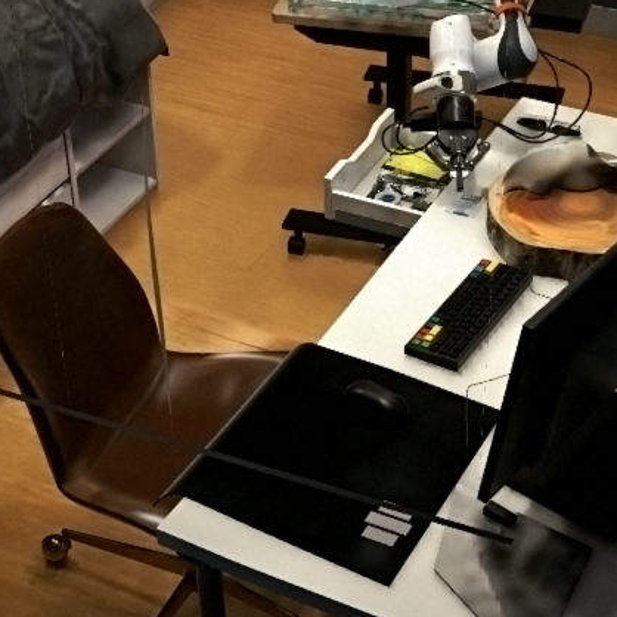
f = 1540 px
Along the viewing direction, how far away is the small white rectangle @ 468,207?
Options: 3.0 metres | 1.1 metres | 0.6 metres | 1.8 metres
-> 3.0 metres
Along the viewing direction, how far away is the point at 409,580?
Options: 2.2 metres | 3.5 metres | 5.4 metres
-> 2.2 metres
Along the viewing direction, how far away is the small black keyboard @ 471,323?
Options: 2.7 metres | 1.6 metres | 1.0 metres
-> 2.7 metres
